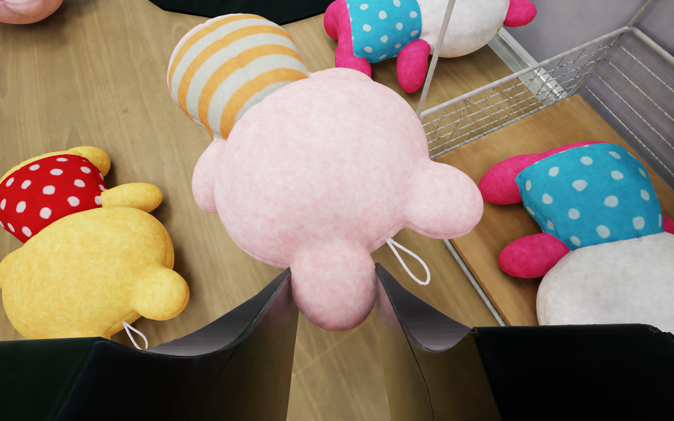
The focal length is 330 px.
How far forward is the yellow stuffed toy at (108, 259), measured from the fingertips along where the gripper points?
1.8 inches
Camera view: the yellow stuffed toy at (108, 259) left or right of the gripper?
left
